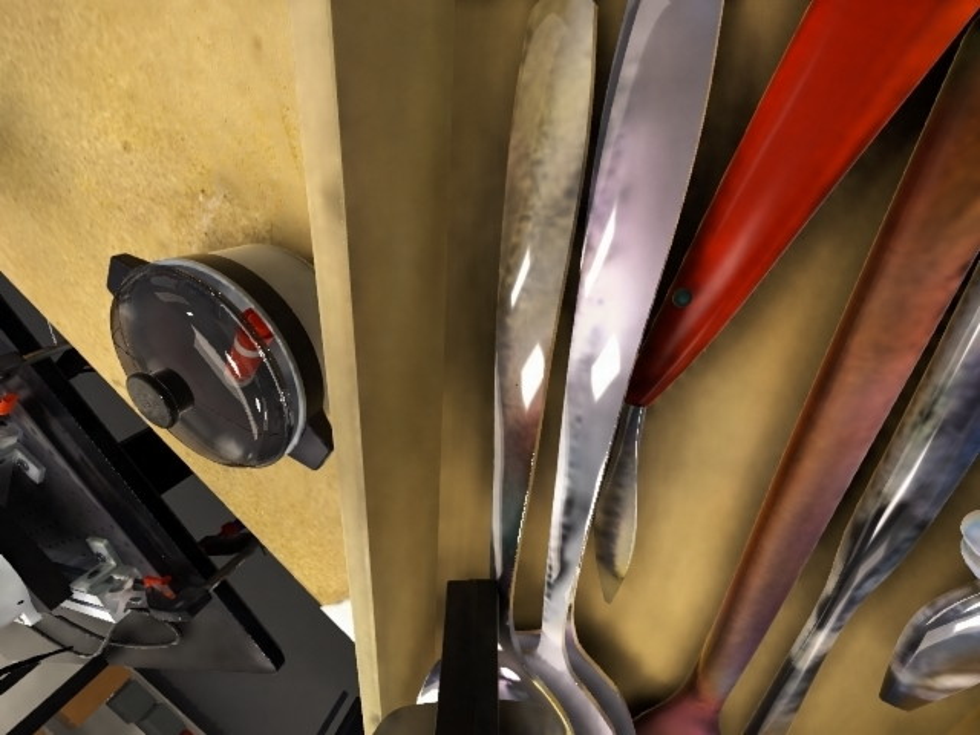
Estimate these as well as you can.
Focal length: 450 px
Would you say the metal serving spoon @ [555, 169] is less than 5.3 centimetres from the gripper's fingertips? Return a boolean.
False
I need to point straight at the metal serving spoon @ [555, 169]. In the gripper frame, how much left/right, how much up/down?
1.6 centimetres to the right, then 9.9 centimetres up
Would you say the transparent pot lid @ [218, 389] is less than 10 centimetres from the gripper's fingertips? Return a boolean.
False
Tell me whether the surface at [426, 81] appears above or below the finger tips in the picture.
Above
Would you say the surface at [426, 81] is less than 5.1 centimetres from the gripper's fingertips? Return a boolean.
False
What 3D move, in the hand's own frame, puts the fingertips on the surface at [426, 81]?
0.7 centimetres to the left, then 11.3 centimetres up, then 1.7 centimetres forward
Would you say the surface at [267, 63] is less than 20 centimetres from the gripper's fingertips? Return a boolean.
False
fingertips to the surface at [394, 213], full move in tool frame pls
1.3 centimetres to the left, then 9.2 centimetres up, then 0.7 centimetres forward
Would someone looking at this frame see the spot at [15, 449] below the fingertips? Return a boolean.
False
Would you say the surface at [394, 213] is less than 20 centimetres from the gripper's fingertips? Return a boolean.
True
